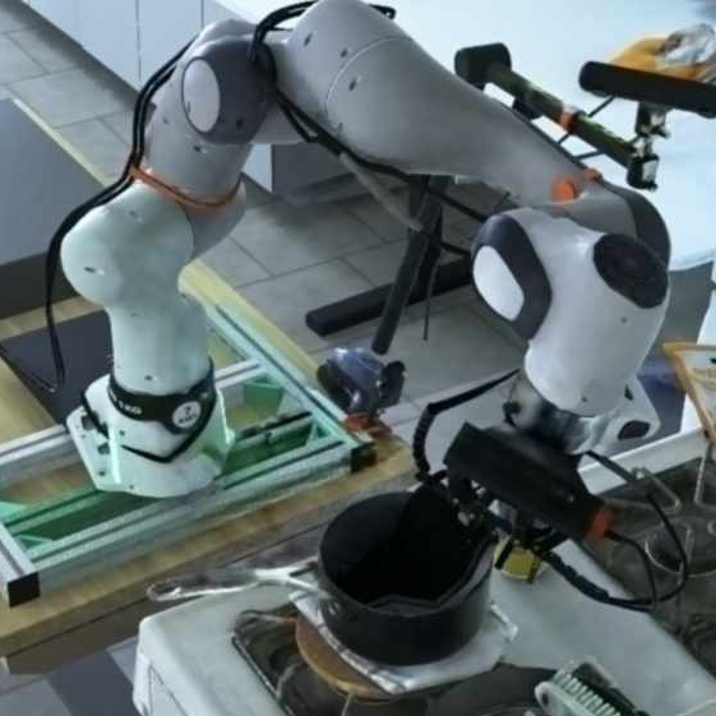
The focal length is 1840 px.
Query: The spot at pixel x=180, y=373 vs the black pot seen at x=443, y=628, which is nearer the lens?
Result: The black pot seen at x=443, y=628
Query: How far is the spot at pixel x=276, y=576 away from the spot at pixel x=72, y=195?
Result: 119 centimeters
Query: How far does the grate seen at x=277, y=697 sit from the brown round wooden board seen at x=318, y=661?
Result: 6 centimeters
